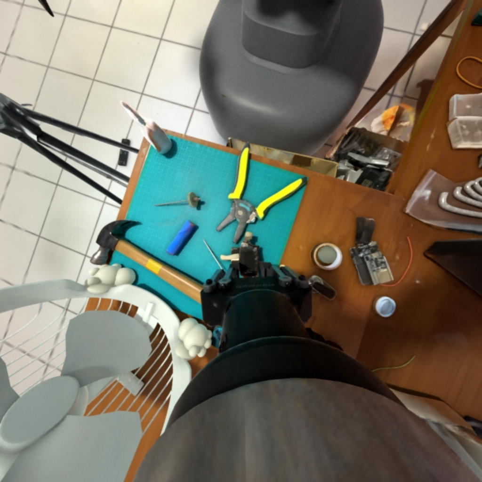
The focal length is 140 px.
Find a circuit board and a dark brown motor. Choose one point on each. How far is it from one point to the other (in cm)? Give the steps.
Circuit board: pixel (378, 270), depth ~ 21.7 cm
Dark brown motor: pixel (245, 258), depth ~ 22.3 cm
Offset across the image ~ 20.6 cm
Depth offset = 22.3 - 21.7 = 0.6 cm
Straight-line distance = sqrt(offset across the image**2 + depth offset**2) = sqrt(20.6**2 + 0.6**2) = 20.6 cm
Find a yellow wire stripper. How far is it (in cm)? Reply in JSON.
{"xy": [241, 208], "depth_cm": 24.5}
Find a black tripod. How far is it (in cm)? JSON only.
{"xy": [16, 119], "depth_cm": 25.5}
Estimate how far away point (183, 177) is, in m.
0.263
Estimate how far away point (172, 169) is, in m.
0.265
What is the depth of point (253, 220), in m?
0.241
